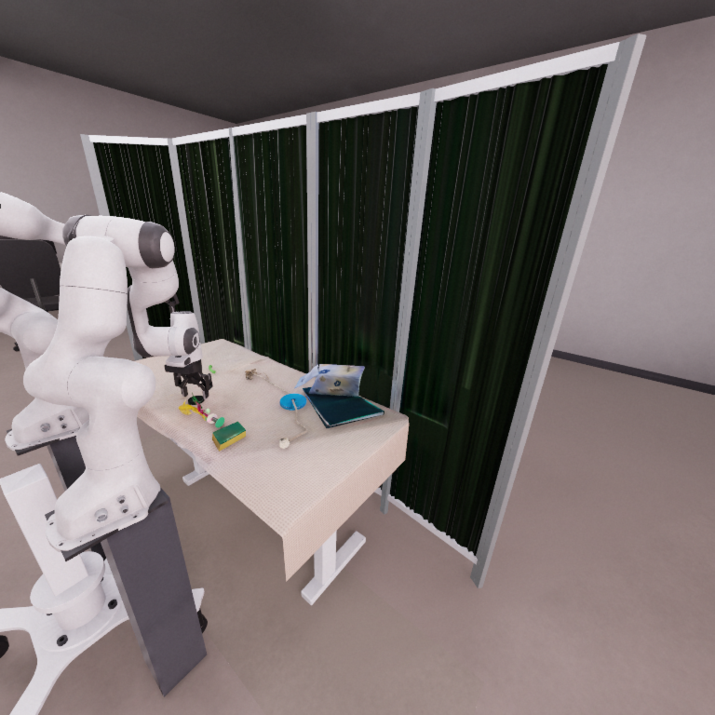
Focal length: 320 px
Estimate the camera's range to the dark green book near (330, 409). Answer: 1228 mm
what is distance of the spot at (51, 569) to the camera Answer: 903 mm
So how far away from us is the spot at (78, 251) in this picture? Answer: 627 mm
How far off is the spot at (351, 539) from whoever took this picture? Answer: 1503 mm
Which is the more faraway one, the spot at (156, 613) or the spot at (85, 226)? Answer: the spot at (156, 613)
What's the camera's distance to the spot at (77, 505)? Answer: 702 mm
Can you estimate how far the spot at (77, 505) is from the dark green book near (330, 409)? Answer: 739 mm
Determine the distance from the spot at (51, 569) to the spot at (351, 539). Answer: 1054 mm
